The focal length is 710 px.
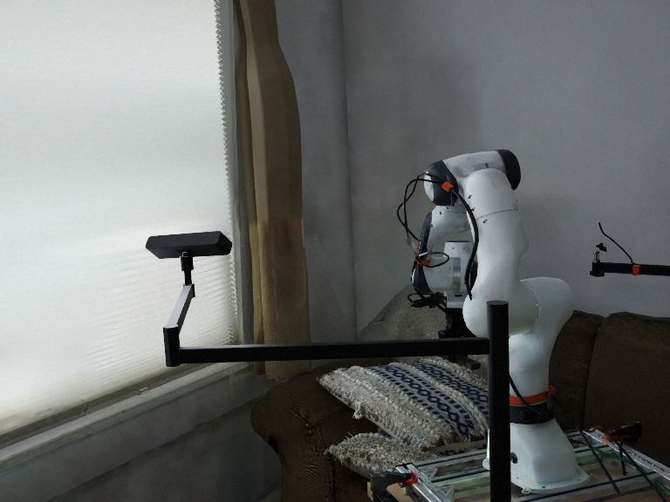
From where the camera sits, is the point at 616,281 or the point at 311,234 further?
the point at 311,234

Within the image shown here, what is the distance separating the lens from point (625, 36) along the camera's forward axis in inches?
93.02

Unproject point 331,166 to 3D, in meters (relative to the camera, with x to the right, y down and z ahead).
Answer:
(-0.016, -0.345, 2.896)

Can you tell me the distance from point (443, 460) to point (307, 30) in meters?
1.80

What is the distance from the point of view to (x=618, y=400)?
2145mm

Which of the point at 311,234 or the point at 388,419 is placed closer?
the point at 388,419

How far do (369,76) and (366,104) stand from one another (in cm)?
11.3

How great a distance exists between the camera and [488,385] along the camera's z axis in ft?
3.30

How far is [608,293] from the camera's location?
2511 millimetres

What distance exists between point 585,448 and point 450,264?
0.58 metres

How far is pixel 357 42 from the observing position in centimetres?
291.2

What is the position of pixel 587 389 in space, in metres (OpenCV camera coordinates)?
(0.789, 0.432, 2.209)

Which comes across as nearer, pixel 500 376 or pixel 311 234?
pixel 500 376

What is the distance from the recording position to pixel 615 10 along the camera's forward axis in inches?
93.20

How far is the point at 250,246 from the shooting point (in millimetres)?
2249

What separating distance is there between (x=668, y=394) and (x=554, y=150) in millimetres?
929

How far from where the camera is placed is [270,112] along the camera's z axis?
2147 millimetres

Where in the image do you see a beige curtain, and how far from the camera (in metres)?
[279, 264], 2.188 metres
